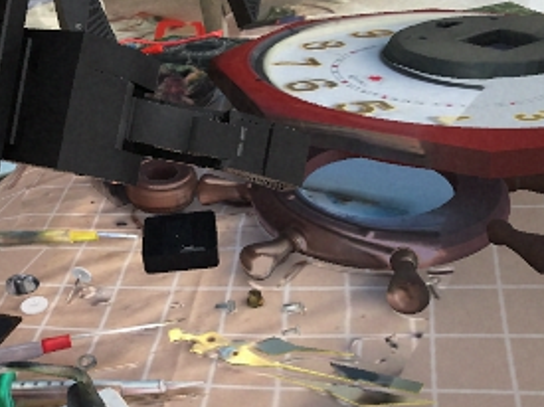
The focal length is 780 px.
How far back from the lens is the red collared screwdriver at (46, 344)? 486 millimetres
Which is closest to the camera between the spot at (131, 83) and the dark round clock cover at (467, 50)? The spot at (131, 83)
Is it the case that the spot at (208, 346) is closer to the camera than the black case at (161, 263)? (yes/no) Yes
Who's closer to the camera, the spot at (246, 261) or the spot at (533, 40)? The spot at (246, 261)
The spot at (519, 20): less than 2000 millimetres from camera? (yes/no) Yes
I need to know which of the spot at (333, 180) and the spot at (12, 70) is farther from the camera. The spot at (333, 180)
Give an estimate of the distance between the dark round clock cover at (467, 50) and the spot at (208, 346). 402 millimetres
